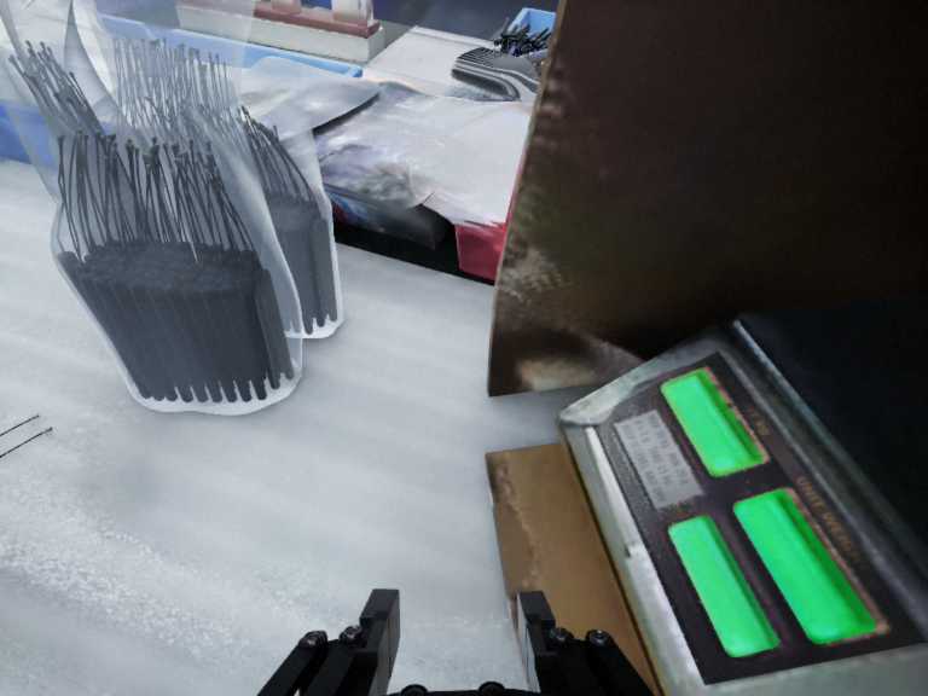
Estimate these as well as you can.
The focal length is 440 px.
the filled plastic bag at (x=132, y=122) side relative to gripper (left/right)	left
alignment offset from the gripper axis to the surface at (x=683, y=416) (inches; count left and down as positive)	[-5.5, -2.1]
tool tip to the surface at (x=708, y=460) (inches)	7.3
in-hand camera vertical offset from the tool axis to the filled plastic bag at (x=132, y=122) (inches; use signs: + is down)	-7.7
